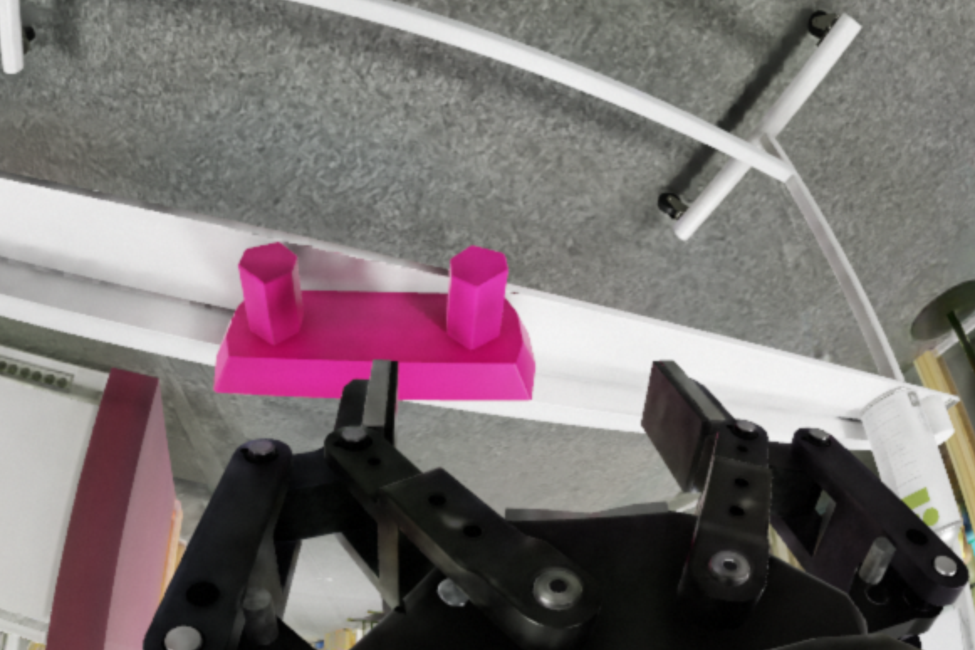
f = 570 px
Gripper vs the spot at pixel 458,261 in the camera picture: move up or move down to point straight at it?
Up from the camera's view.

Gripper vs the spot at pixel 771,390 in the camera picture: move up or move down to point straight at it?
Down from the camera's view.

Gripper vs the spot at pixel 479,261 in the camera picture: move up or move down to point straight at it?
Up from the camera's view.

Please say distance from gripper finger tip until the whiteboard stand at 611,355.
I'd put it at 19.0 centimetres.

